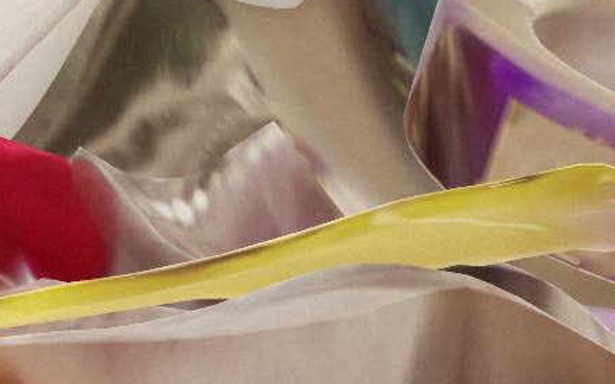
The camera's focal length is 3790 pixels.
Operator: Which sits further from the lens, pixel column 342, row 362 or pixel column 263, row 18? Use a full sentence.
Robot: Checking pixel column 263, row 18 against pixel column 342, row 362, the farther from the camera turns out to be pixel column 263, row 18.
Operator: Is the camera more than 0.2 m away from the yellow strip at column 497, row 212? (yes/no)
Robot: yes
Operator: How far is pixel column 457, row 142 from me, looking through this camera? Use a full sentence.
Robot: Pixel column 457, row 142 has a depth from the camera of 0.442 m.
